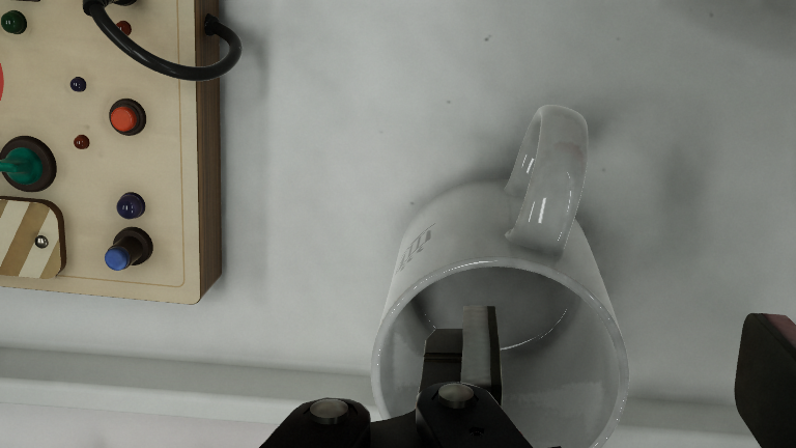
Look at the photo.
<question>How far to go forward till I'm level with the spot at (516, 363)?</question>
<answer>15.5 centimeters</answer>
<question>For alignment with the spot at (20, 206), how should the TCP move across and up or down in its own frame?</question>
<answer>Left: 20.5 centimeters / down: 1.2 centimeters</answer>
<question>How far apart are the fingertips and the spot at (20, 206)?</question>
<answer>25.0 centimeters</answer>
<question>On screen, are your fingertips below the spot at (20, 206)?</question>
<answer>Yes</answer>
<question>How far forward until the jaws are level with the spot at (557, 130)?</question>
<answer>10.4 centimeters</answer>
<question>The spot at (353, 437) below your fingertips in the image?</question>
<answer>Yes</answer>
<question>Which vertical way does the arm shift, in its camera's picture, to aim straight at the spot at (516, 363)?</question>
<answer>Down</answer>
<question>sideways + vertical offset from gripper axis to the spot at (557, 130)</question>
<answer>Left: 0.1 centimeters / up: 2.7 centimeters</answer>
